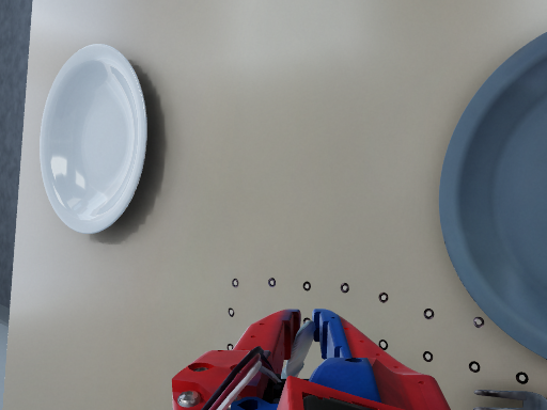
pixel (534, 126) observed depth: 0.297 m.
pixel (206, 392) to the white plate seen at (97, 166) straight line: 0.455 m.
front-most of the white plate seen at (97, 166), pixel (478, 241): Pixel (478, 241).
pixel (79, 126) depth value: 0.569 m.
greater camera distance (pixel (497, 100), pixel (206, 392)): Pixel (497, 100).
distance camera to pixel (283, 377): 0.238 m.
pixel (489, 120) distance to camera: 0.304 m.
